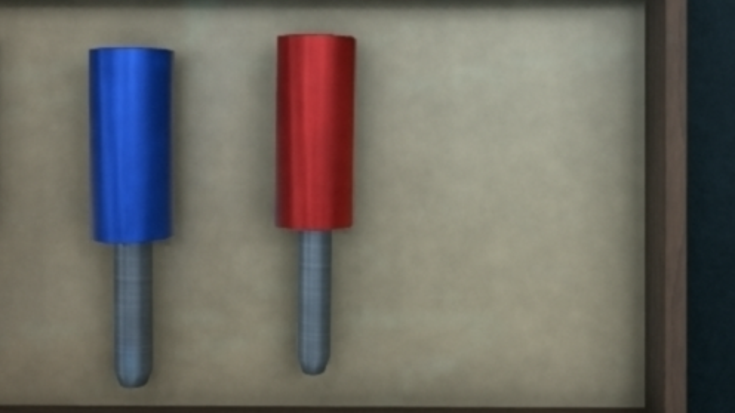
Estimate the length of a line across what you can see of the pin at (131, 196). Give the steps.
Physical size ≈ 8.0 cm
Endpoints: (131, 47), (131, 387)
Apparent size = 387 − 47 = 340 px
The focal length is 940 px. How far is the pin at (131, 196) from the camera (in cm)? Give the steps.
Distance from the camera = focal length × physical size / apparent size = 940 × 8.0 / 340 = 22.1 cm
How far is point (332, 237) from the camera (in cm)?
23.2
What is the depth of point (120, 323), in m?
0.219
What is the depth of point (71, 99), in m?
0.232
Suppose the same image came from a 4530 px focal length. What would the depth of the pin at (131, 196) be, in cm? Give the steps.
Distance from the camera = focal length × physical size / apparent size = 4530 × 8.0 / 340 = 106.6 cm
